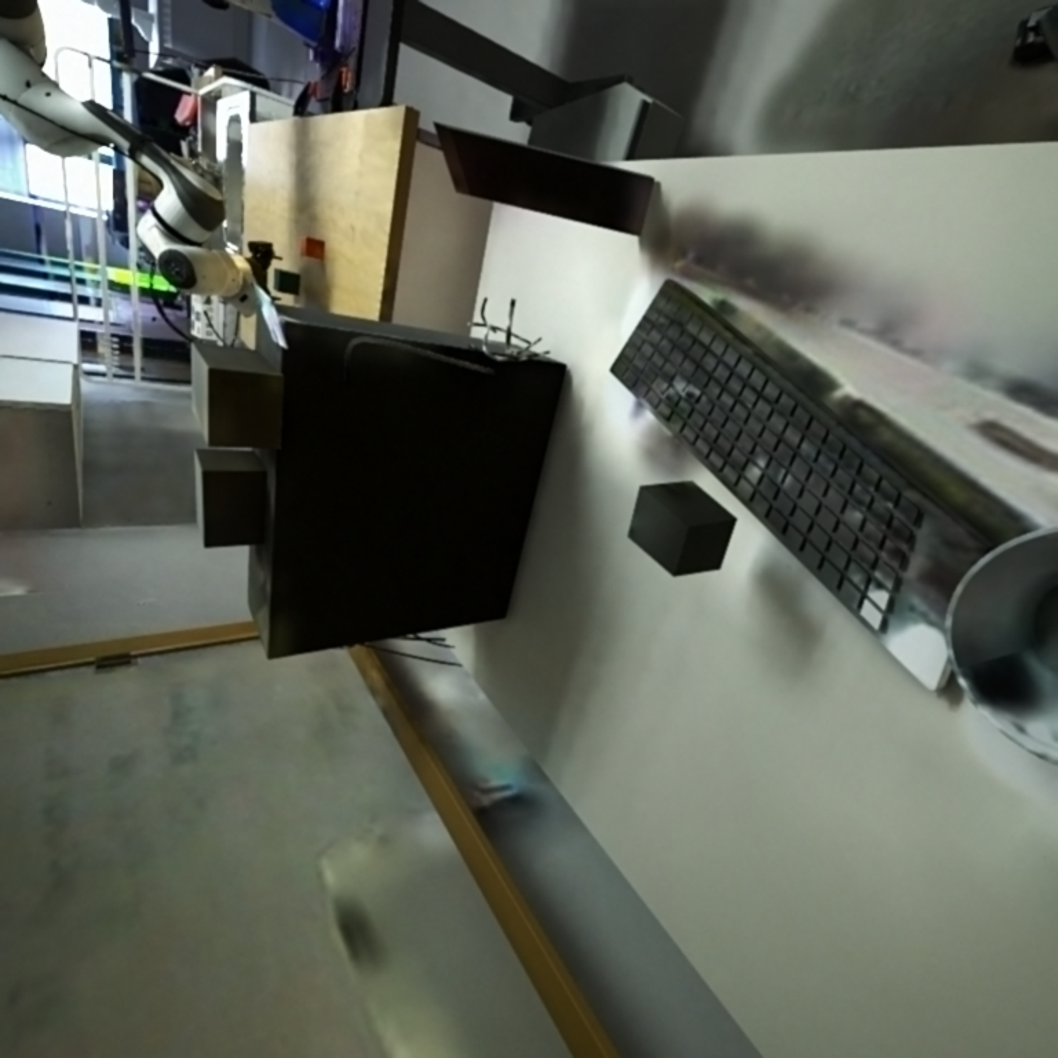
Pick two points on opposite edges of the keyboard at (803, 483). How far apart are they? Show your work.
Actual size ≈ 12.3 cm
Endpoints: (763, 524), (856, 431)
Size in the image = √((856 − 763)² + (524 − 431)²) = 132 px
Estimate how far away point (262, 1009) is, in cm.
60.2
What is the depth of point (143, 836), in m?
0.74
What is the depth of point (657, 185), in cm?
70.2
